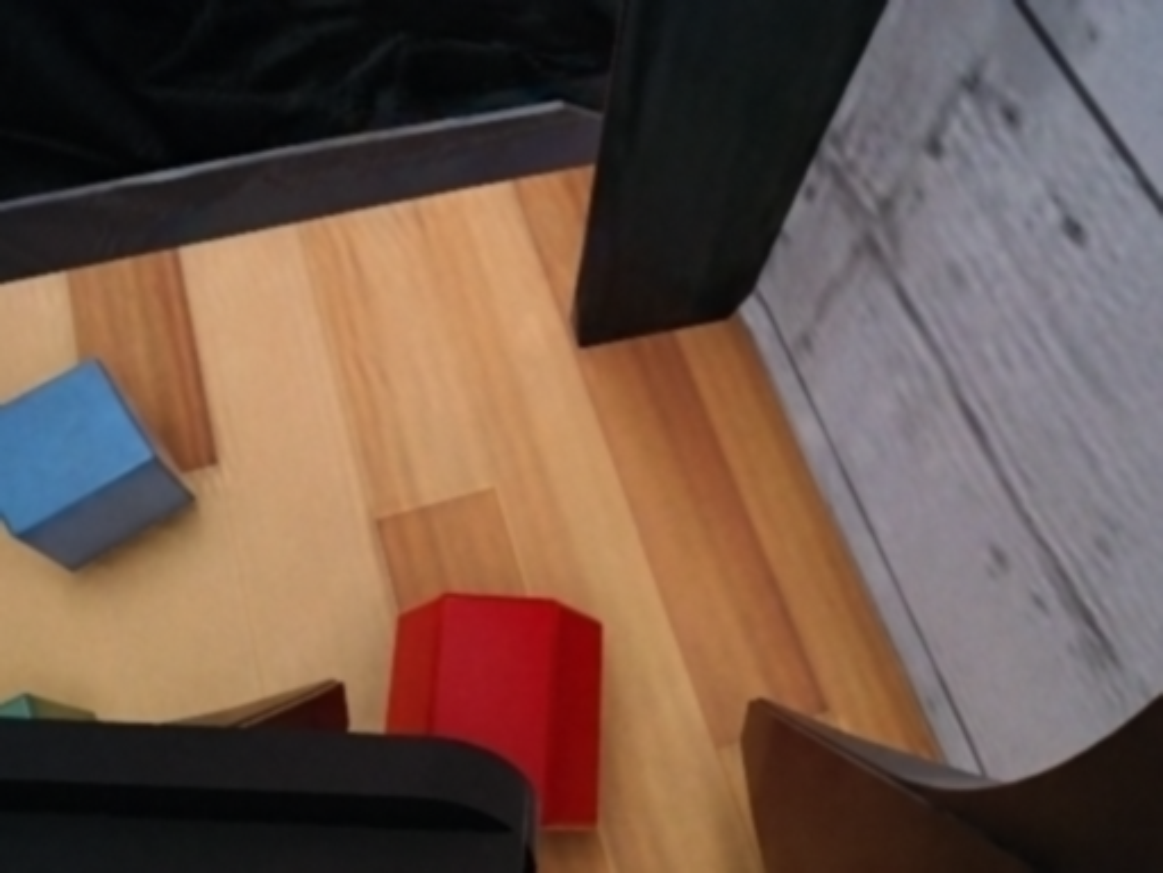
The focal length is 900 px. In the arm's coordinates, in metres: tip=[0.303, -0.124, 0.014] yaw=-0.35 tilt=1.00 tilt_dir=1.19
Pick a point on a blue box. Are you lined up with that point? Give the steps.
Blue box: pixel (89, 439)
Where the gripper would land, going straight down: (545, 711)
Offset right in the picture ~ -0.095 m
Offset up in the picture ~ 0.050 m
Picture right, in the arm's axes = (cos(yaw), sin(yaw)) = (cos(-0.35), sin(-0.35)) = (0.939, -0.343)
Picture up, in the arm's axes = (-sin(yaw), cos(yaw)) = (0.343, 0.939)
Move = offset right * picture right + offset up * picture up = -0.095 * (0.939, -0.343) + 0.050 * (0.343, 0.939) = (-0.072, 0.080) m
Goal = tip + move = (0.303, -0.124) + (-0.072, 0.080) = (0.231, -0.044) m
Distance to move = sqrt((-0.072)**2 + 0.080**2) = 0.108 m
Lined up (within 0.02 m)? 0.108 >= 0.02, so no
